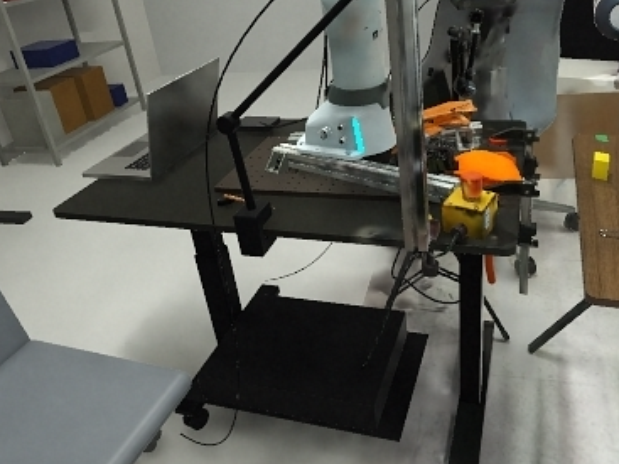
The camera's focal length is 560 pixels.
Could you estimate how far the emergency stop button box located at 464,215 is from the camera?
[a] 3.1 feet
[b] 18.2 feet
[c] 5.6 feet
[d] 10.1 feet
a
Along the viewing direction, how far away is the clamp located at 523,242?
[a] 6.7 feet
[b] 1.8 feet
[c] 3.5 feet
c
Quick check: how far is the emergency stop button box located at 464,215 from the laptop located at 188,107?
[a] 2.5 feet
[b] 9.3 feet
[c] 4.9 feet
[d] 17.8 feet
a
Tell me how far it is between the clamp located at 523,242 and the point at 127,186.
[a] 4.5 feet
[b] 1.3 feet
[c] 1.9 feet
[d] 3.0 feet
d
What distance separates the laptop located at 188,107 from the camera?
[a] 4.6 feet
[b] 9.9 feet
a
Please estimate how far the point at 468,311 lies from the point at 592,409.
[a] 1.6 feet
[b] 2.7 feet
a
Q: distance between the point at 68,434 and the point at 506,140?
[a] 1.5 feet
[b] 3.5 feet
[c] 1.0 feet
[d] 2.3 feet
b
Of the point at 127,186 and the point at 71,409, is the latter farther from the camera?
[a] Yes
[b] No
b
